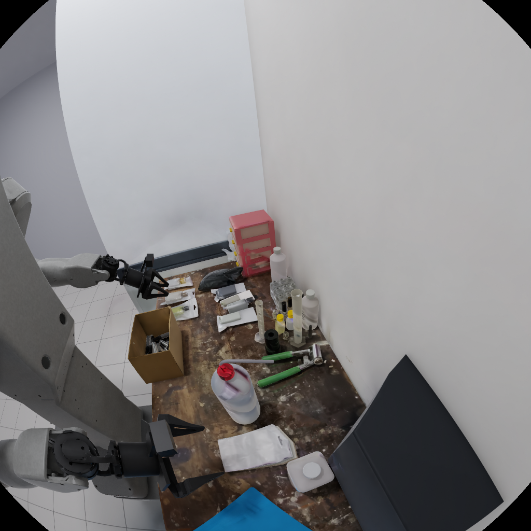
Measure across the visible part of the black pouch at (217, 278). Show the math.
Physical size: about 17.4 cm
Edges: (199, 283), (241, 273)
Size in the image = sqrt((241 - 199)^2 + (283 - 273)^2) = 43 px
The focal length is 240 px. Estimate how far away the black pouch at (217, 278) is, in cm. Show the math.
Distance from the camera = focal length * physical size / size in the image = 240 * 17.4 / 43 = 97.1 cm
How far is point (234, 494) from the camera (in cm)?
33.8
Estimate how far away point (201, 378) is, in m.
0.61
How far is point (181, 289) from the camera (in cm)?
94.7
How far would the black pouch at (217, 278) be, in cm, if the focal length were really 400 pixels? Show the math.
Distance from the camera = focal length * physical size / size in the image = 400 * 17.4 / 43 = 161.9 cm
